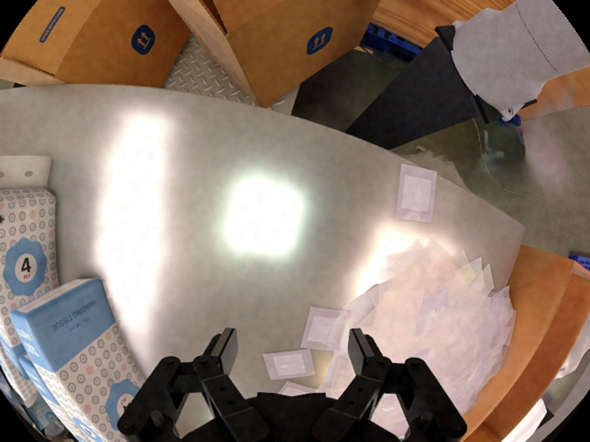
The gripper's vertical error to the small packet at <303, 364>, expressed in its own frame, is 5.0 in down.
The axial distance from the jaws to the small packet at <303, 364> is 4.8 in.
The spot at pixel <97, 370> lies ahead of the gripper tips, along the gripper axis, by 1.4 in.
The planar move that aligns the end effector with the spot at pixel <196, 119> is 4.6 in to the left and 7.8 in up.
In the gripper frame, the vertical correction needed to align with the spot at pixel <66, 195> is 4.7 in up.
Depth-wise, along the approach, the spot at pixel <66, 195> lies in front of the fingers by 4.3 in.
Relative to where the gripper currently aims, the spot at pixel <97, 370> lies 11.0 in to the left and 5.2 in down.
